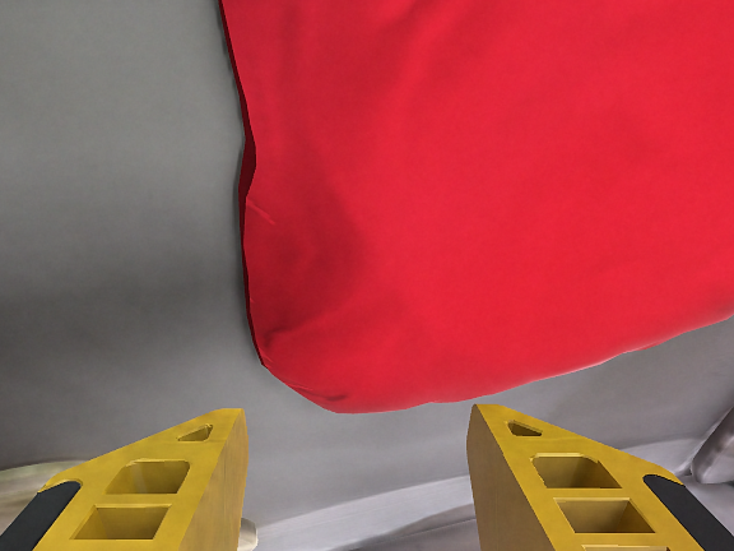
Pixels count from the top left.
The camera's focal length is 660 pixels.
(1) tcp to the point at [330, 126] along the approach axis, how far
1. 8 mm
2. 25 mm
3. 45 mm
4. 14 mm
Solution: 3
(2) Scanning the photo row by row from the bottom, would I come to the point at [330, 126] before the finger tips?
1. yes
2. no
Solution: 2
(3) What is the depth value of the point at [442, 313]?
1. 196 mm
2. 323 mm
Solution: 1
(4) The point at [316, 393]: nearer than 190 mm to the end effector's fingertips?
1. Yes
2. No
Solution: 1
